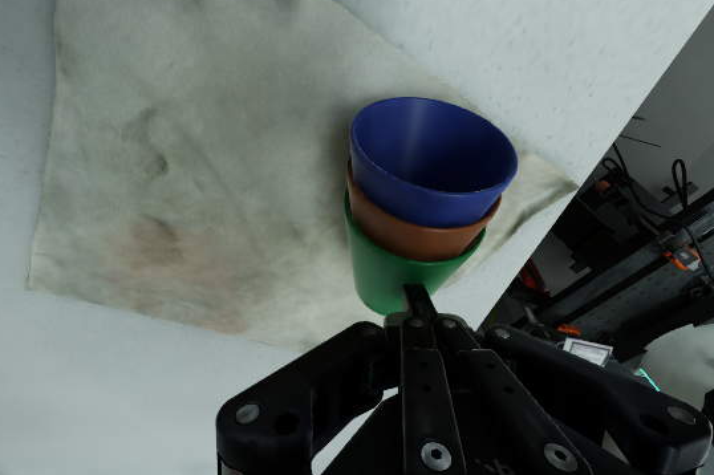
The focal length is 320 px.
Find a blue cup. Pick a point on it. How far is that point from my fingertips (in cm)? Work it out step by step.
Where the fingertips would meet: at (412, 301), depth ≈ 16.7 cm
Blue cup: at (441, 165), depth ≈ 19.1 cm
Forward = object depth − fingertip depth = 19.1 − 16.7 = 2.4 cm
Right of the fingertips ≈ 2.1 cm
Down from the fingertips ≈ -7.4 cm
Distance = √(forward² + right² + down²) = √(2.4² + 2.1² + (-7.4)²) = 8.1 cm
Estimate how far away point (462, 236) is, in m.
0.14
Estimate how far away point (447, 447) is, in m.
0.07
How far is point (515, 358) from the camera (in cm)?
10.8
